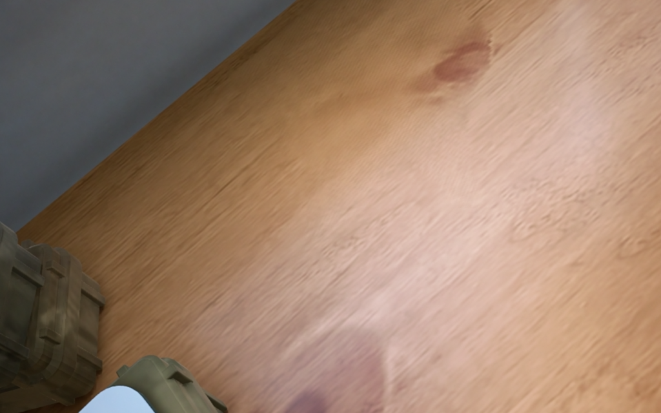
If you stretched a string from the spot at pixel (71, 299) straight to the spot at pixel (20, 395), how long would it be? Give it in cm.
4.6 centimeters
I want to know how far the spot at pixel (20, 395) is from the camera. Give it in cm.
34.2 centimeters
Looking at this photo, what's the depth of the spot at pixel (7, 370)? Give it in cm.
31.7 centimeters
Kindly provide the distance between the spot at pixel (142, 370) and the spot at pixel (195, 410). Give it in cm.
2.8 centimeters
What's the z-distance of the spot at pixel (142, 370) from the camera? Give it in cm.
30.0 centimeters
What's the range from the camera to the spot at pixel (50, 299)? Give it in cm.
34.5 centimeters
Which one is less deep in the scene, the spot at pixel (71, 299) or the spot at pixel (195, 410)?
the spot at pixel (195, 410)
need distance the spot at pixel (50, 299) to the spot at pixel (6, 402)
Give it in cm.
5.5 centimeters
